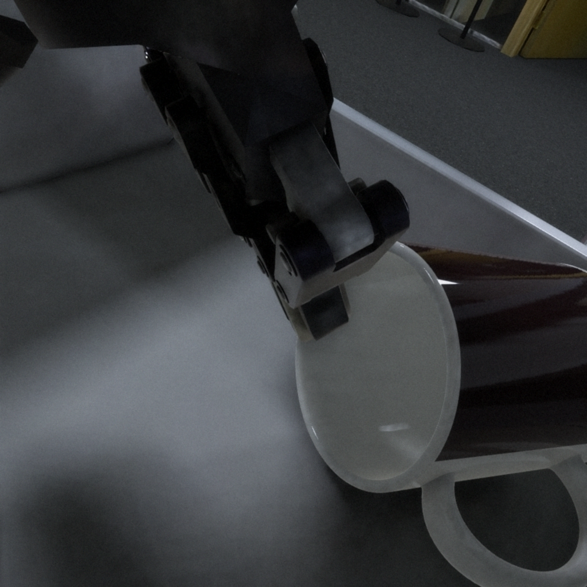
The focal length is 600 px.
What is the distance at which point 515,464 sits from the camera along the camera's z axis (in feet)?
0.635

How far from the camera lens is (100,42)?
4.50 inches

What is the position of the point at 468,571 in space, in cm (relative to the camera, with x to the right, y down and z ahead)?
(4.9, 7.8, 17.0)

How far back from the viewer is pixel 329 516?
211 millimetres

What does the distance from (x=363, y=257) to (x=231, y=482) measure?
0.112 metres

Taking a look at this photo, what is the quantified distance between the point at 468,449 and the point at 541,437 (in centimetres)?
3.2

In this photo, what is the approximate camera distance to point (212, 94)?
119 millimetres

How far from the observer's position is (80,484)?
0.192 m

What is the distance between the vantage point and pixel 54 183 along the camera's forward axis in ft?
0.996

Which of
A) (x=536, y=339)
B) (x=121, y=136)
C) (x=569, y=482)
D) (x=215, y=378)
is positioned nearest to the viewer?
(x=536, y=339)

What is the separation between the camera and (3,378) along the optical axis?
21.2cm

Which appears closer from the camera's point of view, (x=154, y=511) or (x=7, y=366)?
(x=154, y=511)

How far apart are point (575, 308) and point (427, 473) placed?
0.251 ft

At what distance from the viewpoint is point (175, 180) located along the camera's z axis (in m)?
0.338

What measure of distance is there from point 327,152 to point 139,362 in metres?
0.143

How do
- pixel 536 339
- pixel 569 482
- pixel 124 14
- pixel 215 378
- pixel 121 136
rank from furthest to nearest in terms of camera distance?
pixel 121 136 > pixel 215 378 > pixel 569 482 > pixel 536 339 > pixel 124 14

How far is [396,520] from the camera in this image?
21.8 cm

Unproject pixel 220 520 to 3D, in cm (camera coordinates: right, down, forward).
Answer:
(-2.4, 7.4, 19.8)

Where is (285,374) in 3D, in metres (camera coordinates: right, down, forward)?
(-0.003, 0.034, 0.255)

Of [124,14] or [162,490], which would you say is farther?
[162,490]

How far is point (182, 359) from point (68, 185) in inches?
4.87

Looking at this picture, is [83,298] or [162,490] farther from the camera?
[83,298]

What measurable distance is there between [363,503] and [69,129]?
0.725 ft
